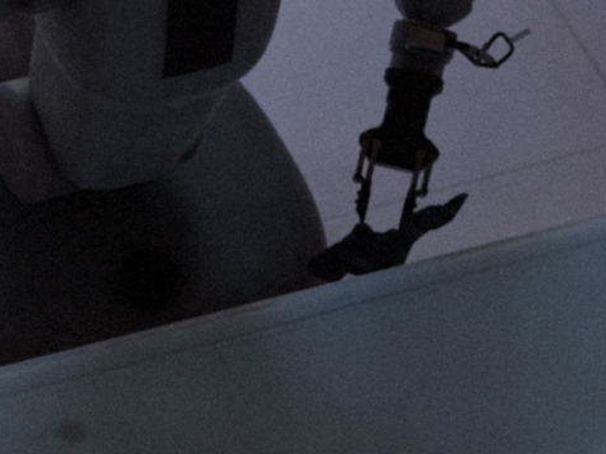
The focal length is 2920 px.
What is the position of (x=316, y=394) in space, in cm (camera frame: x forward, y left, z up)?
(301.6, -1.4, -17.3)

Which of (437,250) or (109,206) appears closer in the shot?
(109,206)

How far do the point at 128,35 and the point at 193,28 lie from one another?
0.069 m

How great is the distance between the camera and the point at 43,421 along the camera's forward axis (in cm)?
293.8

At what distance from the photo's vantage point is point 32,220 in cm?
332.8

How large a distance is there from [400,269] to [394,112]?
25.3cm

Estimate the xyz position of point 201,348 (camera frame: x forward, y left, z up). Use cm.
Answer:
(302.9, 10.5, -12.6)

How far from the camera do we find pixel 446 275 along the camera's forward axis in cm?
314.6

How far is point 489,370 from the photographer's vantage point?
3073 mm

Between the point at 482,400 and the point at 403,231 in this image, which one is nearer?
the point at 482,400

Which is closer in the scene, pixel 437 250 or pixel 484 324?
pixel 484 324

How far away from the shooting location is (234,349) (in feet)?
9.958

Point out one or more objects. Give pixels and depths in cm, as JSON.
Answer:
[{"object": "dark grey cloth", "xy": [335, 261], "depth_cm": 324.3}]

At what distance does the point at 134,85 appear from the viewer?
117.27 inches

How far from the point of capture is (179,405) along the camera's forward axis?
2.979 meters

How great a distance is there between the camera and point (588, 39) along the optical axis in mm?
4035

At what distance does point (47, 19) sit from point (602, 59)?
1.219 meters

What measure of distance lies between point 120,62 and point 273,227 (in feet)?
1.601
